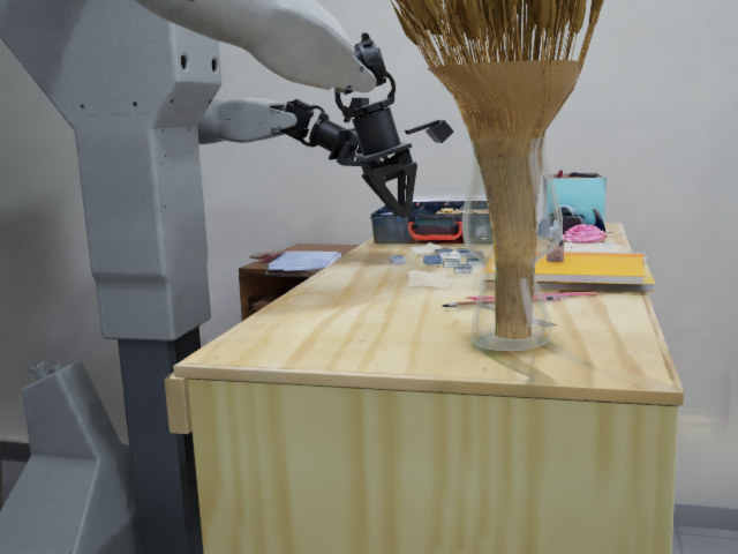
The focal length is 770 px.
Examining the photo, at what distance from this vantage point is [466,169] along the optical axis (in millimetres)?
2088

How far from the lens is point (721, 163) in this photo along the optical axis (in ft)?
6.293

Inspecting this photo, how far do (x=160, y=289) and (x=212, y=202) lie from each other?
3.059 ft

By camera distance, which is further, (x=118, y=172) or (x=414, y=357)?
(x=118, y=172)

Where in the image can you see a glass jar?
[513,225]

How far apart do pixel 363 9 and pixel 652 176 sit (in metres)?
0.874

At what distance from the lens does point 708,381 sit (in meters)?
2.038

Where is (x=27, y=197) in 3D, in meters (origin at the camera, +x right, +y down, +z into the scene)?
(-1.099, -0.254, 2.480)

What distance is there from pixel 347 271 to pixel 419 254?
15.6cm

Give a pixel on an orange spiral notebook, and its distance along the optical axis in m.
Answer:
(579,261), 0.984 m

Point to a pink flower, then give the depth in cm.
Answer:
(590, 231), 124.3 cm

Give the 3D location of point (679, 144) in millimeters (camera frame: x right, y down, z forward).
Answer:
(779, -331, 1934)

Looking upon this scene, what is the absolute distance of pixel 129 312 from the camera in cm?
144.1

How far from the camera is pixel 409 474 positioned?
671 millimetres

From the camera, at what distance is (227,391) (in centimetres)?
70.1

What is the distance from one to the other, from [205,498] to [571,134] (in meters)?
1.548

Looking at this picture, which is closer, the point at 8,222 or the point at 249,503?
the point at 249,503

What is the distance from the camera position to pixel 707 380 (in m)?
2.038

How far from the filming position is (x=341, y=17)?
209.1 centimetres

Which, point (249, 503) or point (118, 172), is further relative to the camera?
point (118, 172)
